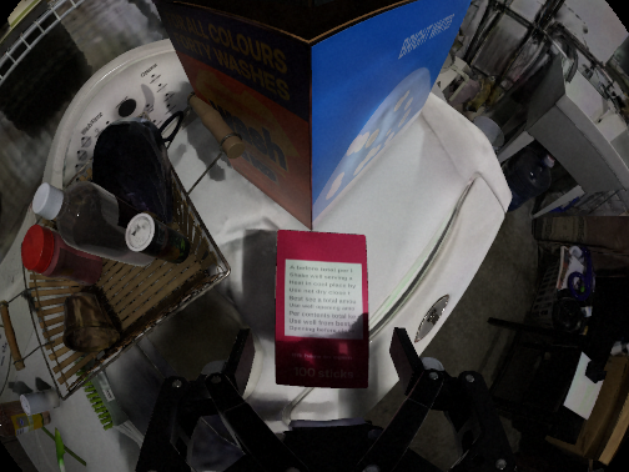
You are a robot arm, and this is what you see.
Of the two, the pink box seen at (341, 335) and the spot at pixel (311, 229), which one is farther back? The spot at pixel (311, 229)
Find the real distance, not the image one, between the pink box seen at (341, 335) and the basket seen at (231, 147). 17 centimetres
How far is the spot at pixel (452, 408) from where the picture was taken? 10 centimetres
From the viewpoint of this shot, is the basket seen at (231, 147) under 30 centimetres away? Reply YES or NO. YES
